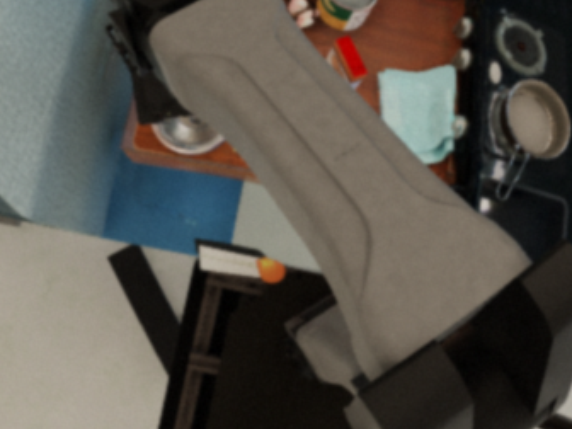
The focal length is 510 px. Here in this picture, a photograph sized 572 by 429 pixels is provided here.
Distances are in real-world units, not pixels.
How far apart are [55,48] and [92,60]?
0.255 feet

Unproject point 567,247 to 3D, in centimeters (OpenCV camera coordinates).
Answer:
(9.6, 0.9, 15.4)

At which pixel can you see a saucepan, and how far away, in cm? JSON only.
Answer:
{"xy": [526, 118], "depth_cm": 58.1}

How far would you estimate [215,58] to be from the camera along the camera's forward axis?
0.206m

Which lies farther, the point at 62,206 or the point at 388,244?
the point at 62,206

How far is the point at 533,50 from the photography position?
0.607 metres

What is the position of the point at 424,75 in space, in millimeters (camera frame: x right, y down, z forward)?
(178, -177, 616)

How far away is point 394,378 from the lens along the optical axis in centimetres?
14.2

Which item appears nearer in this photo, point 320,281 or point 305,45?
point 305,45

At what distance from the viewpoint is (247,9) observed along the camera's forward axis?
21.6 centimetres

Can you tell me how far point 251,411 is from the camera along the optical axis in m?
0.526

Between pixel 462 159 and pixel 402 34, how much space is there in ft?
0.586

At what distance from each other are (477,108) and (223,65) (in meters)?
0.465

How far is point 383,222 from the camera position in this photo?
16.7 cm

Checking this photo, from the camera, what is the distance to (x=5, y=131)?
0.464 m

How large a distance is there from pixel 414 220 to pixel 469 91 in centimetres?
49.6

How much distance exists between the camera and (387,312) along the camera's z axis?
0.504 feet

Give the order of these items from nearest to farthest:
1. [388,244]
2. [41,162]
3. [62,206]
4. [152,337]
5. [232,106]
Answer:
[388,244] < [232,106] < [41,162] < [62,206] < [152,337]
